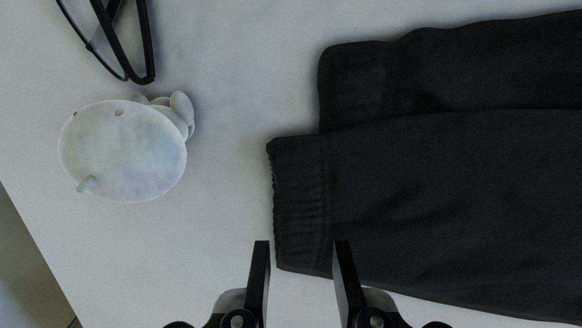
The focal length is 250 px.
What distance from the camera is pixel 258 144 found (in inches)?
5.90

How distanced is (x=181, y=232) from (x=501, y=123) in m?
0.221

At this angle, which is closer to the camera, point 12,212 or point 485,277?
point 485,277

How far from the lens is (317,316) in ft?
0.813

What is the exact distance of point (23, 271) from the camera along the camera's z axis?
1.369 feet

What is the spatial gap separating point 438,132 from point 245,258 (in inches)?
6.76

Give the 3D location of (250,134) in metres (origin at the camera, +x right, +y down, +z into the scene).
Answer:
(-0.024, -0.018, 0.146)

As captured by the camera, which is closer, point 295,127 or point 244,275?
point 295,127

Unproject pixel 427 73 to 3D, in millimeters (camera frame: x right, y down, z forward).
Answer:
(63, -42, 113)

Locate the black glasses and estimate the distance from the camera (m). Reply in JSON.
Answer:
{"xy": [86, 20], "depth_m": 0.110}

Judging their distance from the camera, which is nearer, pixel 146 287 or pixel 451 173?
pixel 451 173

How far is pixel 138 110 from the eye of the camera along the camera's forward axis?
0.100 m

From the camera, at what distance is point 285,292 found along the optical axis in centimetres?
23.1

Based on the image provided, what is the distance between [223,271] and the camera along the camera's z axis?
22.2 centimetres

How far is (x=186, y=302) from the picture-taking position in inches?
10.07

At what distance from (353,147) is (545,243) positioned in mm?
149

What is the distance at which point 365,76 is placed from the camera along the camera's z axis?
0.382 feet

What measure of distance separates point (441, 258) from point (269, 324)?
191mm
